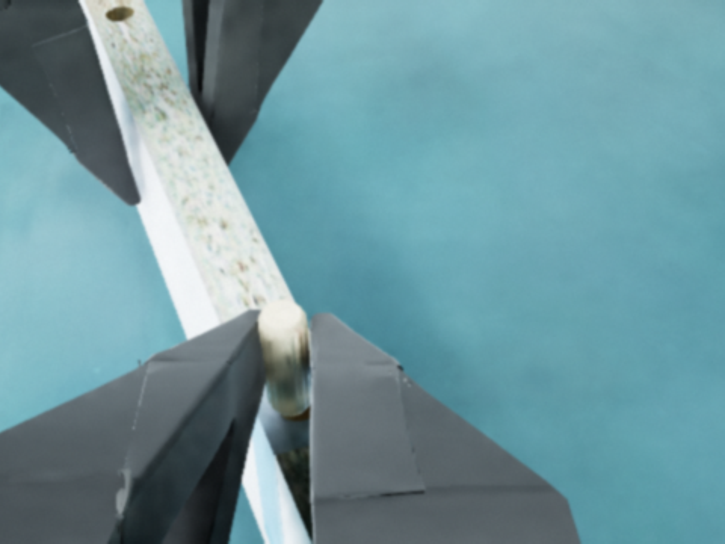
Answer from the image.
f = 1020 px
Find the distance between the light wooden rod at pixel column 277, row 316 and the camera. Report lengths in centimeters.
around 16.1 centimetres
For this image, determine the depth of the spot at pixel column 123, row 482. Report lengths in centimeters.
around 10.3 centimetres
how about the spot at pixel column 493, row 469, is it farther than 8 centimetres from the camera
Return a boolean.
true
Please compute the straight-line distance between the spot at pixel column 493, row 469 and the light wooden rod at pixel column 277, row 316. Report lengths in centimeters.
around 6.3 centimetres
